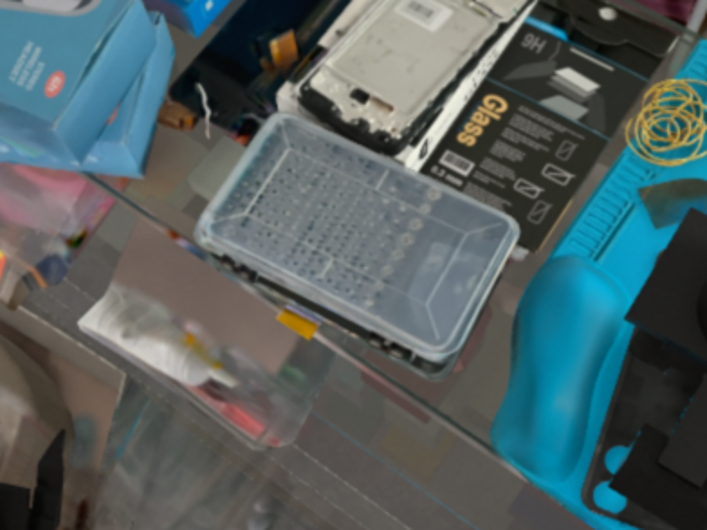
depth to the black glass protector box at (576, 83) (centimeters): 65.1
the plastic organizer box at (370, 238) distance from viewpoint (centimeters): 56.9
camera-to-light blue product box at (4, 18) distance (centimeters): 58.9
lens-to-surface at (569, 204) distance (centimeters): 62.1
